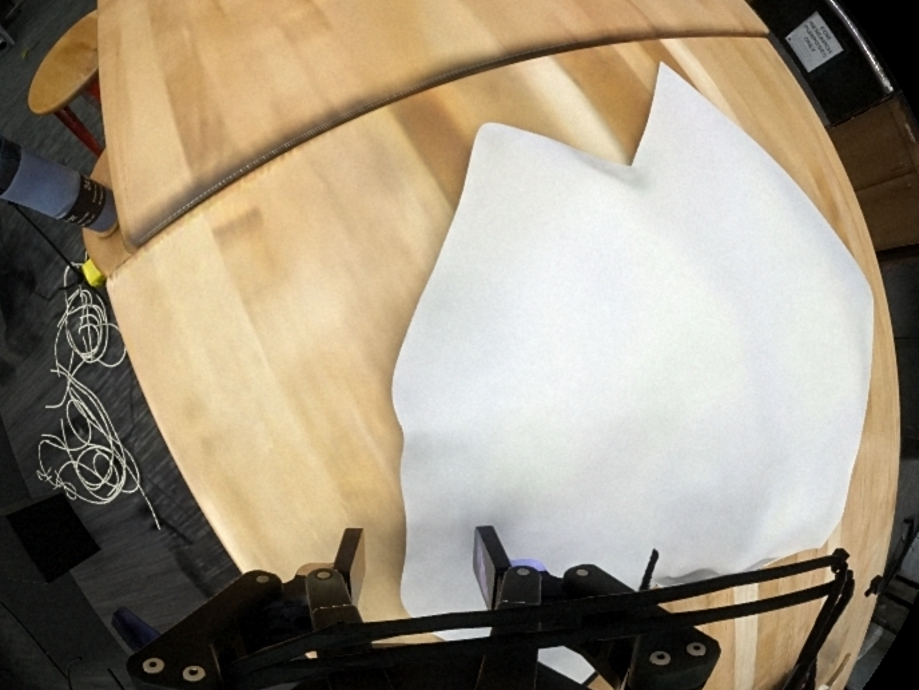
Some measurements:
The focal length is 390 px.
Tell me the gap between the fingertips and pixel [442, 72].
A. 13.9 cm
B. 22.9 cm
B.
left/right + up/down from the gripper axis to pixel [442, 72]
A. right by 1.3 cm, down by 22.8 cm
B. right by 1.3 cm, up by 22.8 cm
B.
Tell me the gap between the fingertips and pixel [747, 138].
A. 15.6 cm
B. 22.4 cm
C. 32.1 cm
C.
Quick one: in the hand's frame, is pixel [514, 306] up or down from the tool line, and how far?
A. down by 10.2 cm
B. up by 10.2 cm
B.
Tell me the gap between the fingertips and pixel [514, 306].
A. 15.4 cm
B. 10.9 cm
B.
